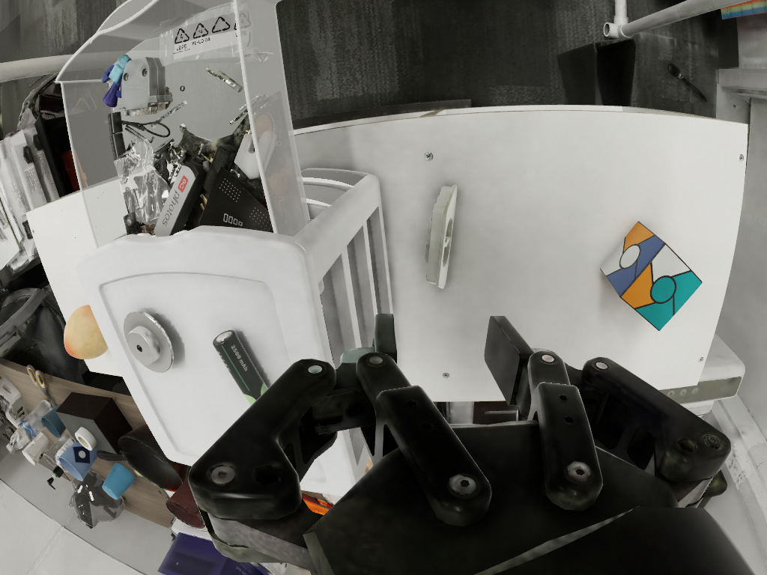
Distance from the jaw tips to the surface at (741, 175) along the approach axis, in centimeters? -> 11.3 centimeters
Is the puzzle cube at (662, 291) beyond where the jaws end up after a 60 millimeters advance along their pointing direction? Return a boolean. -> True
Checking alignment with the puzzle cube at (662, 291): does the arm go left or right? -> Right
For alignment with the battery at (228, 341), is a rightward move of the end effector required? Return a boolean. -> False
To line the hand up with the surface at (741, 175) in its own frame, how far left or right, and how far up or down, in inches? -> 12.4 inches to the right, 3.5 inches up
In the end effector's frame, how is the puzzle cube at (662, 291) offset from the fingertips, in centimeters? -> 20.3 centimeters to the right, 1.7 centimeters down, 9.0 centimeters forward
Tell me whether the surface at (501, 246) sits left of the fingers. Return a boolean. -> False
